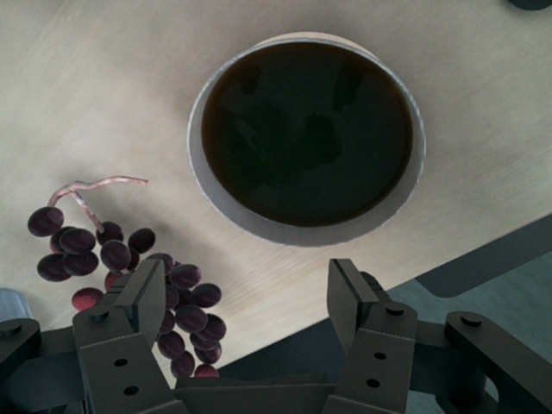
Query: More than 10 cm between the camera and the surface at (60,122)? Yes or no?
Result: Yes.
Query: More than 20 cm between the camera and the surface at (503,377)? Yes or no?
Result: No.
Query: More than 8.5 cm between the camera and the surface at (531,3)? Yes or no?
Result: Yes.
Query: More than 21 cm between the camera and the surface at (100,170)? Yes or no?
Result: Yes.
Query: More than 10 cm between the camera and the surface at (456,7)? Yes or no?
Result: Yes.
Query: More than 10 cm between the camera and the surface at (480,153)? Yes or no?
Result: Yes.
